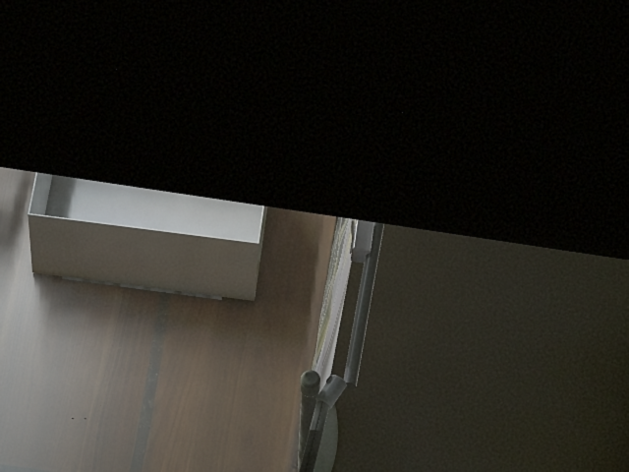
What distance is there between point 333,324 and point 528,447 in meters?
1.655

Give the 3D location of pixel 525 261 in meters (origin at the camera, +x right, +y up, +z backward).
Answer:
(0.452, -0.054, -5.371)

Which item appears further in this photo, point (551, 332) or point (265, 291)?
point (551, 332)

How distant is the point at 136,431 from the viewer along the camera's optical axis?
13.599 ft

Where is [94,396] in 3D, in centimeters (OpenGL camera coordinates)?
(-36.6, -26.8, -417.2)

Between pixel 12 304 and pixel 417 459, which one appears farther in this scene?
pixel 417 459

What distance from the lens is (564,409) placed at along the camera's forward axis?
17.041 ft

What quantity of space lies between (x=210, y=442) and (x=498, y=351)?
124.8cm

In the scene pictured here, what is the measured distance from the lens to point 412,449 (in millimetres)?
5124

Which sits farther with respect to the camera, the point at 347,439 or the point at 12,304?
the point at 347,439

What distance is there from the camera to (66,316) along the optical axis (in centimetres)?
424.7

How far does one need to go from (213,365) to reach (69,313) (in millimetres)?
264

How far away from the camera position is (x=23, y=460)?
4105 mm

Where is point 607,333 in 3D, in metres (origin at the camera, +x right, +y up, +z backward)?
(0.620, -0.207, -5.292)

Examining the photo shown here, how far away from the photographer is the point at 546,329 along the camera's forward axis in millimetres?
5288

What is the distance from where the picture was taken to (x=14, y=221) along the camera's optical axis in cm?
433.4

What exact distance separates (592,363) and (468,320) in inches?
10.83

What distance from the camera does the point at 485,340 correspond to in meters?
5.265

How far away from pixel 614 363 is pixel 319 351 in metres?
1.508

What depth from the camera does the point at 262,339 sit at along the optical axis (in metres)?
4.247

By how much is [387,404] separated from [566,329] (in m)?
0.426
